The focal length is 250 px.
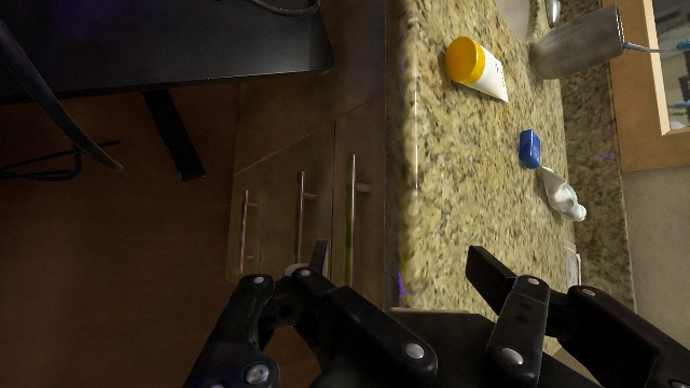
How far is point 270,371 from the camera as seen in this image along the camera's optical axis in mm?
65

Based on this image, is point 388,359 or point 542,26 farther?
point 542,26

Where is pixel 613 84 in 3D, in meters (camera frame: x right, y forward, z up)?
(0.549, 0.516, 0.224)

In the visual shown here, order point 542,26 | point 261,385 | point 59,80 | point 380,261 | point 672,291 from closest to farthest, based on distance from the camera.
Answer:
point 261,385, point 59,80, point 380,261, point 672,291, point 542,26

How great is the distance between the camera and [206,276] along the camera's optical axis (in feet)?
2.759

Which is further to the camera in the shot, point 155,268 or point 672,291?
point 155,268

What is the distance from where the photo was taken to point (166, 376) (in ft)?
2.479

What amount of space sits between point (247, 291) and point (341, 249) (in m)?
0.243

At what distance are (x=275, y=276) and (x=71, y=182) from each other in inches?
25.36

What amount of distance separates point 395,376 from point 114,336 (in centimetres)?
96.7

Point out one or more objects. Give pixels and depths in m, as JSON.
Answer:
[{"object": "blue case", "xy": [528, 144], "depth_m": 0.375}, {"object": "clear plastic packet", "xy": [569, 265], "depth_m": 0.489}, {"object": "bathroom furniture", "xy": [251, 230], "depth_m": 0.633}, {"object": "crumpled white toothpaste tube", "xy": [563, 196], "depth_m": 0.427}, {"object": "metal toothbrush cup", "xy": [603, 42], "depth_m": 0.392}]

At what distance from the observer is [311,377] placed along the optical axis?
3.402ft

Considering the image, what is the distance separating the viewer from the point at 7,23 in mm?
164

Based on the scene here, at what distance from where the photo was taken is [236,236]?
73.6 centimetres

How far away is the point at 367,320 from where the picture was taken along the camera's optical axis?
0.077 m

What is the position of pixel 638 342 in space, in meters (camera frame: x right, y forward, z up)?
(0.092, 0.080, -0.047)

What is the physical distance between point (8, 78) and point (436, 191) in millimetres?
322

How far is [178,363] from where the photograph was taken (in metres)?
0.776
